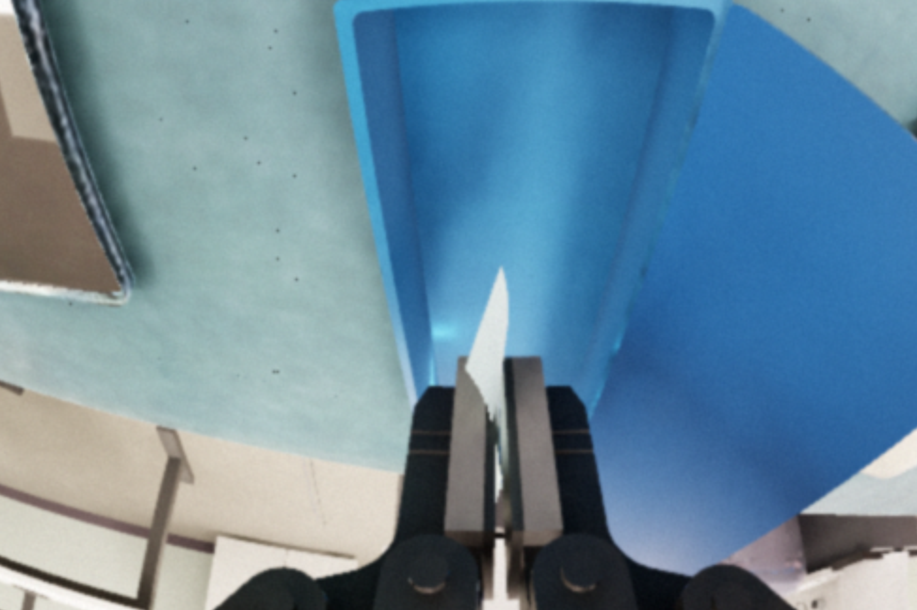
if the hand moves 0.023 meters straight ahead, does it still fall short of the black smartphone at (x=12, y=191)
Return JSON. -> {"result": true}
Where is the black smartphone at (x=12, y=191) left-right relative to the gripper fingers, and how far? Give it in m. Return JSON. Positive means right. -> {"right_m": -0.129}
